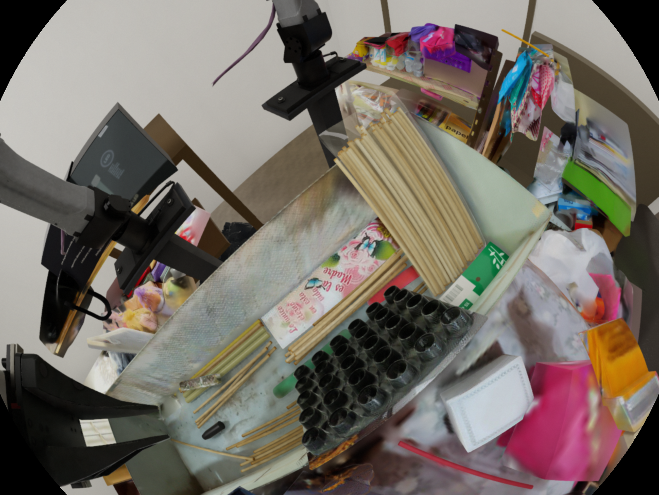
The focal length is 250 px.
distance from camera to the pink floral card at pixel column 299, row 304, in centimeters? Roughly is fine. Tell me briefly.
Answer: Roughly 25 cm from the viewpoint.
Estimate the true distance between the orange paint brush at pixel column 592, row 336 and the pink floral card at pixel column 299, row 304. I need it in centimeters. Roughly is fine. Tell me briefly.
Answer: Just about 24 cm.
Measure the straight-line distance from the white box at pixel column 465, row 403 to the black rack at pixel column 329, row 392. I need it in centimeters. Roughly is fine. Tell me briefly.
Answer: About 9 cm, straight-line.
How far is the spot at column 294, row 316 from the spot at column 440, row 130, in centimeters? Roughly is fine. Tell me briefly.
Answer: Around 22 cm.
